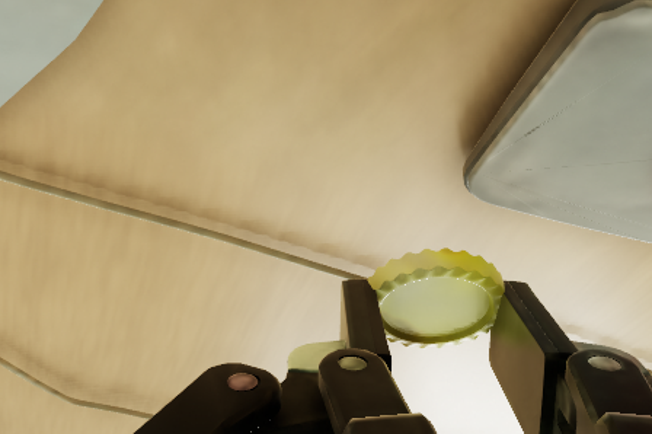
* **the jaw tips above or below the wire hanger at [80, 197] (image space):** below
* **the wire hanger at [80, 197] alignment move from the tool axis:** left: 87 mm and up: 23 mm
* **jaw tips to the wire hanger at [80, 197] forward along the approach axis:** 22 mm
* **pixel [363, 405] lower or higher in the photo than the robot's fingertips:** lower
